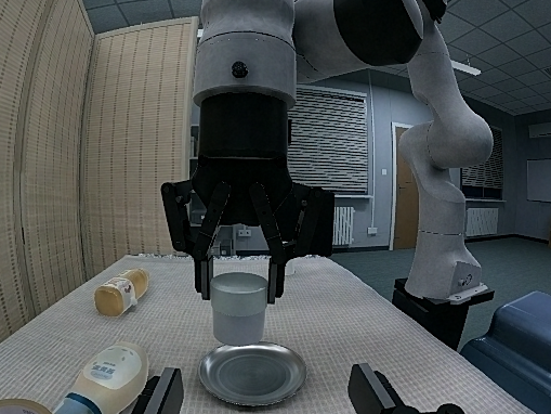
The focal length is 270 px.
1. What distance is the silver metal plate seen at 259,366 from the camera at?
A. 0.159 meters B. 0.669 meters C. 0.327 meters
C
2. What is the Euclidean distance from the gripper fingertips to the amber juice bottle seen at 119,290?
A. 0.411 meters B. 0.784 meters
A
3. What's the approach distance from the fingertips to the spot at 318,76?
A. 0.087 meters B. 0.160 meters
B
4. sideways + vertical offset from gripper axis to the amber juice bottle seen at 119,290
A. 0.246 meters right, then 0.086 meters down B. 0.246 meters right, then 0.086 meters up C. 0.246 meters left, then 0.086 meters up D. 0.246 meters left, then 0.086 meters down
D
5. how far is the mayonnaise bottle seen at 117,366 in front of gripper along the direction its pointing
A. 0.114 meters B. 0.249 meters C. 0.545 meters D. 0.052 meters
A
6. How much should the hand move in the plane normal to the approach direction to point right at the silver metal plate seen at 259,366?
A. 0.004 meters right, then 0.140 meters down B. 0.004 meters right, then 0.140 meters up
A
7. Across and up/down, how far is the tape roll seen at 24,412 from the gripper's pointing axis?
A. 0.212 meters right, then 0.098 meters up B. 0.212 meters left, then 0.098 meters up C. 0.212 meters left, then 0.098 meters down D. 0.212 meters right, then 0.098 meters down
C
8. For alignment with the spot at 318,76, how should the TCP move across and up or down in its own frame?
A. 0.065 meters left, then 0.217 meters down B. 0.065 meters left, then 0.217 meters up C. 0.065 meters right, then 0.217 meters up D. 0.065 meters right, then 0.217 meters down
C
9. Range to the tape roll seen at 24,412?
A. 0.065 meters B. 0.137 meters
B
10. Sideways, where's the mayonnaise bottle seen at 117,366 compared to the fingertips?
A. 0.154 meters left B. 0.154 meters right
A
